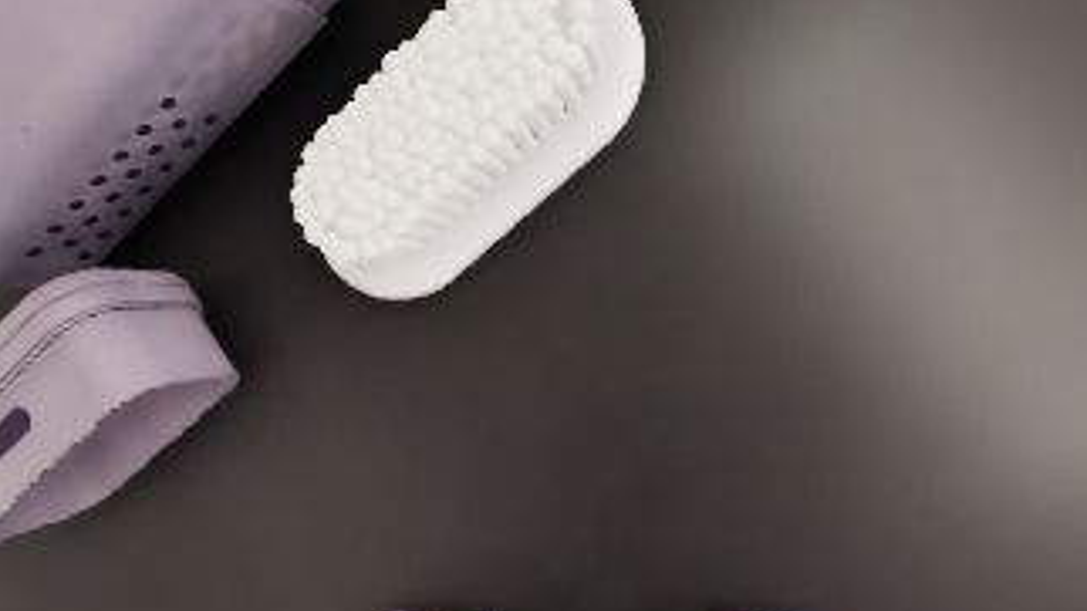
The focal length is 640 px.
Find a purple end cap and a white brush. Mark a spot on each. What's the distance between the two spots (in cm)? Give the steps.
Purple end cap: pixel (129, 346), depth ~ 14.3 cm
White brush: pixel (531, 52), depth ~ 12.5 cm
Gap across the image ~ 10.6 cm
Depth gap = 14.3 - 12.5 = 1.8 cm
Distance = sqrt(gap across the image**2 + depth gap**2) = sqrt(10.6**2 + 1.8**2) = 10.8 cm
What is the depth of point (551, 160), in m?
0.15
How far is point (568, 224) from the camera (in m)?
0.15
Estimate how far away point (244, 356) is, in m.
0.17
